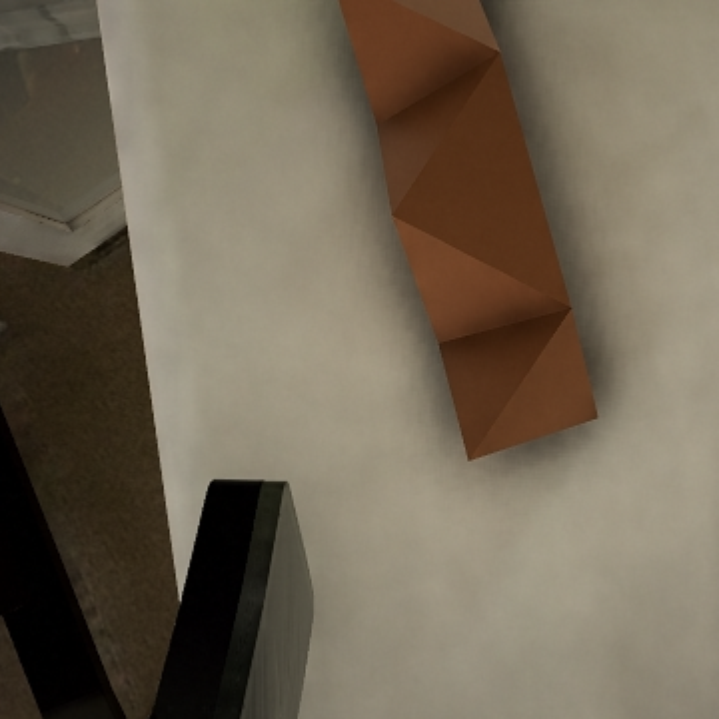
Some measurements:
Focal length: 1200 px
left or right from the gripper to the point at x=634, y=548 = Right.
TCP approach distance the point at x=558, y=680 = 21 mm.
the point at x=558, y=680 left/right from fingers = Right by 5 mm.
